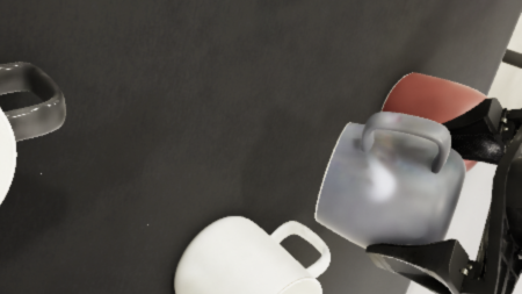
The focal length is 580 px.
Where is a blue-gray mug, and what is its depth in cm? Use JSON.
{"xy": [407, 179], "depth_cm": 38.8}
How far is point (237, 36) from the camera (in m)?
0.429
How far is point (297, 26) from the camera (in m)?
0.468
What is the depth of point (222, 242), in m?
0.471
